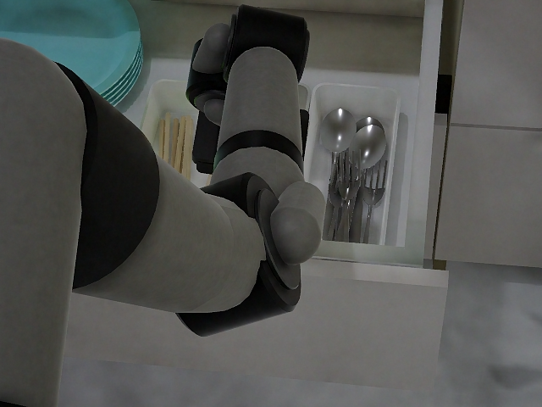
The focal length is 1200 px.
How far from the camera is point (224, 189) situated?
0.705 m

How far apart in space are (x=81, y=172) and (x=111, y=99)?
877 millimetres

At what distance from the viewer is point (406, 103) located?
1.367 m

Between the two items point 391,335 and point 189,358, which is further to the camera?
point 189,358

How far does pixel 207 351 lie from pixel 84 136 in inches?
28.01

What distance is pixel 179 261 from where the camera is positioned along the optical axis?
577 mm

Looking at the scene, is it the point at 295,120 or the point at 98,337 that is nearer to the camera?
the point at 295,120

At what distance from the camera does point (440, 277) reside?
1.028 metres

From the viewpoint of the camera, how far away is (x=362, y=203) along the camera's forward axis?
1277 millimetres

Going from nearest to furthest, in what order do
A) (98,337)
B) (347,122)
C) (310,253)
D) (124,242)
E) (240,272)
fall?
1. (124,242)
2. (240,272)
3. (310,253)
4. (98,337)
5. (347,122)

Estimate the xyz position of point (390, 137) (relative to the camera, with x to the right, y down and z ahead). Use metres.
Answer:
(0.133, -0.073, 1.332)

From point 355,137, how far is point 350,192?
0.258ft

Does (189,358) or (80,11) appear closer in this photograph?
(189,358)

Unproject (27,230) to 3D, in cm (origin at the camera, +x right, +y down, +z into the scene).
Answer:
(-9.1, 1.0, 44.9)

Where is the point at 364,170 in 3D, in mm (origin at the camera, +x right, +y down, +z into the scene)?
(101, -36, 1300)

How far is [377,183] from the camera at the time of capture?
129.3 cm

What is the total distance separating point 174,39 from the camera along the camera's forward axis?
4.727 ft

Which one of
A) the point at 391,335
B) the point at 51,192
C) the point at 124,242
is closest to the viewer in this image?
the point at 51,192

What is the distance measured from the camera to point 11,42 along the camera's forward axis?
18.83 inches

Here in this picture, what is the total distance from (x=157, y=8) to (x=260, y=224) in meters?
0.828

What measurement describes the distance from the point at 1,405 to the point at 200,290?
20.7cm

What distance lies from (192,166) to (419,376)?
13.85 inches

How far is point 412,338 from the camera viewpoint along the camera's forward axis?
3.612ft
